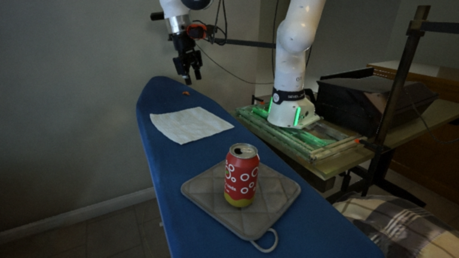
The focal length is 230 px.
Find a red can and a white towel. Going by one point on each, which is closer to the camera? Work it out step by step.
Red can: at (237, 159), depth ~ 42.0 cm
White towel: at (173, 125), depth ~ 80.3 cm
Comparison: 42.0 < 80.3
Closer: red can
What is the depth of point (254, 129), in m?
1.025
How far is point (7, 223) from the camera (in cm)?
135.6
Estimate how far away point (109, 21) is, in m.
1.197
